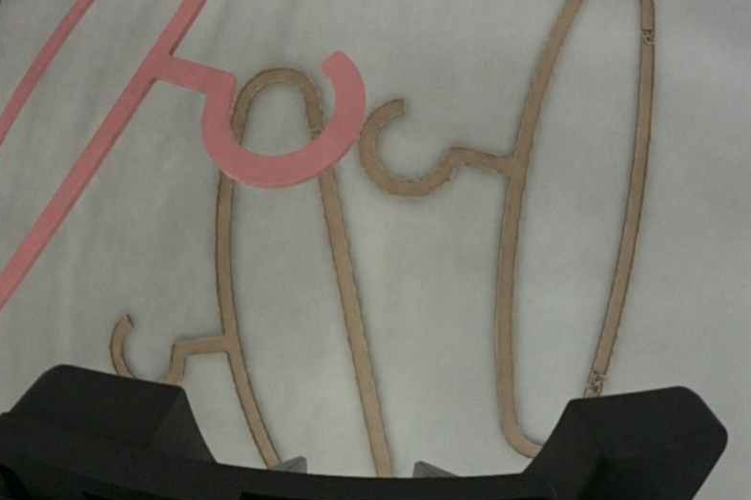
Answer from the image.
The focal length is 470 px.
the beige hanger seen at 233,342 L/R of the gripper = left
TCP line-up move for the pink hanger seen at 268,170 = 1.6 inches left / 3.2 inches up
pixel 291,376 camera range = 13.4 inches
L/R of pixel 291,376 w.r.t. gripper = left
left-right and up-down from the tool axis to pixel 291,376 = 2.2 inches left / 4.0 inches down
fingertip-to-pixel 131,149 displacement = 8.4 inches left / 2.3 inches up / 10.7 inches forward
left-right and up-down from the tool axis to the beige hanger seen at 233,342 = 4.1 inches left / 3.2 inches down
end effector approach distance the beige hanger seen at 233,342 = 7.5 inches
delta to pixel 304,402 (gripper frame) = 1.8 inches left / 4.7 inches down / 6.6 inches forward
